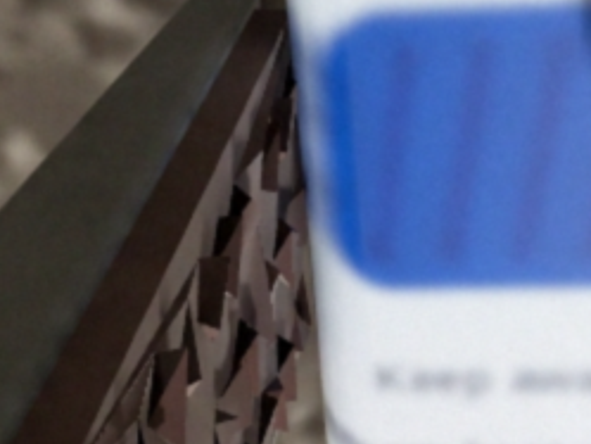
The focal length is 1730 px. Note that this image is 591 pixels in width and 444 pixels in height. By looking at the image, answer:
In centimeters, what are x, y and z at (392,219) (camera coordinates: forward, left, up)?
(8.9, -0.5, 0.0)

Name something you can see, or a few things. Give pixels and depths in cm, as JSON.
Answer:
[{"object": "white lighter", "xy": [509, 255], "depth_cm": 8.9}]

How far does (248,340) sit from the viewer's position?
74mm

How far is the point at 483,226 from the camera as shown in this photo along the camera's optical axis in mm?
89

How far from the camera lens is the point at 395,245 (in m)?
0.09

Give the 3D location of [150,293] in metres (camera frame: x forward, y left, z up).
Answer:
(0.057, 0.005, -0.002)

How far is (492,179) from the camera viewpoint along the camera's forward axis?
0.09 m

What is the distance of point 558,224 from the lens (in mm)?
88

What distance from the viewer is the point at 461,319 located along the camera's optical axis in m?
0.09

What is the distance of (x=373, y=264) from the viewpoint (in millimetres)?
90

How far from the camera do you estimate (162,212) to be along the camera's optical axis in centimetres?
6.4
